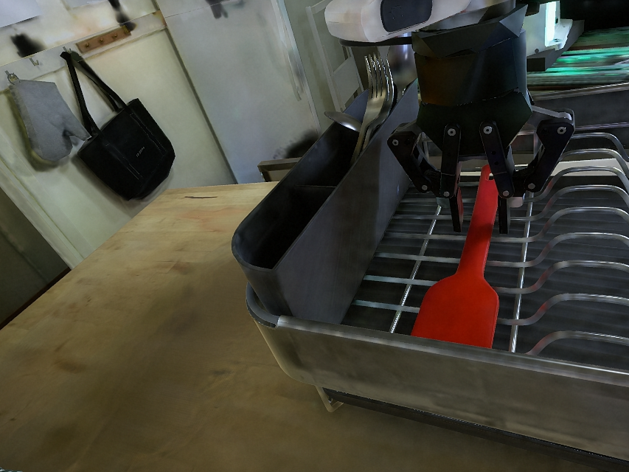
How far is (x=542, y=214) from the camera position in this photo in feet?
1.134

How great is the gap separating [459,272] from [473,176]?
0.185 meters

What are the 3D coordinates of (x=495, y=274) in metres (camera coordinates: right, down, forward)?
(0.156, 0.033, 0.341)

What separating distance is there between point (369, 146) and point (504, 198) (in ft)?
0.387

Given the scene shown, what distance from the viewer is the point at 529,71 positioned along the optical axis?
67.3 centimetres

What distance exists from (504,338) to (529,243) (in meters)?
0.115

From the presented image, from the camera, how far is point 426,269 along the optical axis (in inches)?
14.56

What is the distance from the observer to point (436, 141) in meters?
0.318

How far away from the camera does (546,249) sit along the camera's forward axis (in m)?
0.297

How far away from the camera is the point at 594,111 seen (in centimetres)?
37.8

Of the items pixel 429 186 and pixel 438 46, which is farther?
pixel 429 186

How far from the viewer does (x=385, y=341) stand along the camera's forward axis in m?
0.212

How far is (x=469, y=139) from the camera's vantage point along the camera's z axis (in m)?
0.303

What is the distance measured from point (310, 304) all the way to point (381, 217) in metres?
0.146

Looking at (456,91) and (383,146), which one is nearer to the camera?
(456,91)

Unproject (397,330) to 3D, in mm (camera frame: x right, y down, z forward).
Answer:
(67, 76, 324)
